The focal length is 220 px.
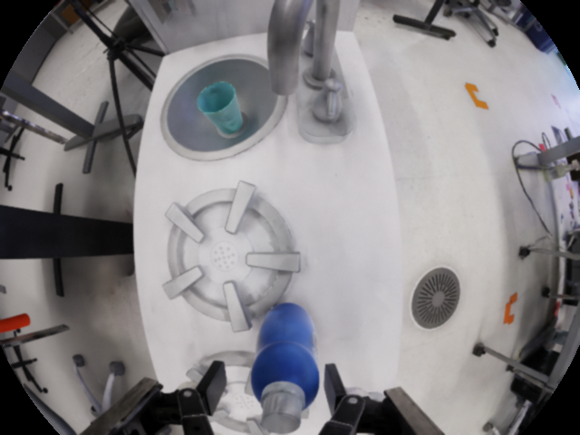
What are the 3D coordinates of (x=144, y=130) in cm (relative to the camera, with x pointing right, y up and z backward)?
(-19.3, 11.6, -22.8)

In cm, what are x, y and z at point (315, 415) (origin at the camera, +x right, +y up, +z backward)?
(3.1, -23.8, -18.5)

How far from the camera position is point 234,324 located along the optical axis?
17.6 centimetres

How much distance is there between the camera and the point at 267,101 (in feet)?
0.867

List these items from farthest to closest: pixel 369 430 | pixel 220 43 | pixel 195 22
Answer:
1. pixel 220 43
2. pixel 195 22
3. pixel 369 430

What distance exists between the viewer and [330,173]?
0.701ft

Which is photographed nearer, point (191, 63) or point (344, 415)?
point (344, 415)

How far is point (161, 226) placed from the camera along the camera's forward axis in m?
0.214

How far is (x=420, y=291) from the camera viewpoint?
0.618m

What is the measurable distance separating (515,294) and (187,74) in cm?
138.8

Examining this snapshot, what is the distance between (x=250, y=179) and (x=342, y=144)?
10.2 cm

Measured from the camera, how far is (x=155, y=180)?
0.220 meters

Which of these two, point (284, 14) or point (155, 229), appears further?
point (155, 229)

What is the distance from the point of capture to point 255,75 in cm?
25.3

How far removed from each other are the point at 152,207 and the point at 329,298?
0.217m

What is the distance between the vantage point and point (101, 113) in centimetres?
71.9

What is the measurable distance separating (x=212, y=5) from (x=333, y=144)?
25.1 cm
